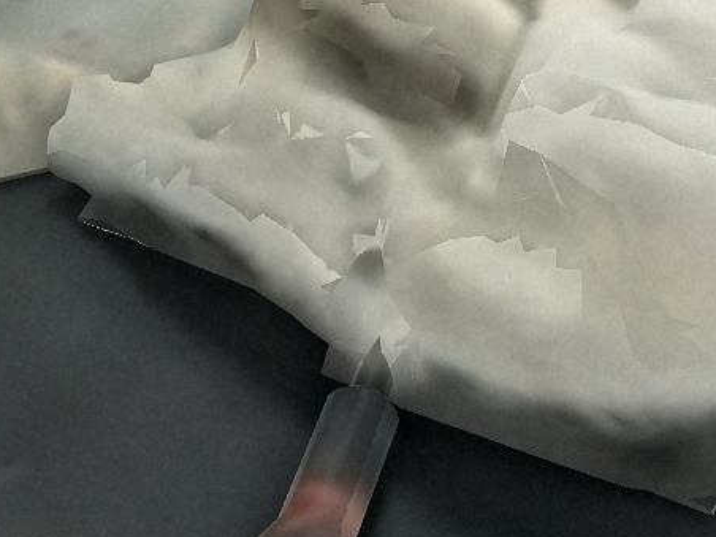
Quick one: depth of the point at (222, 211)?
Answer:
193 millimeters
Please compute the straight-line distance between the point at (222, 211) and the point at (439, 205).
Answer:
31 millimeters
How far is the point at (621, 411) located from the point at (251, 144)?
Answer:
56 millimeters
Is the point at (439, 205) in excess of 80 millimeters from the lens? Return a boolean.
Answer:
true
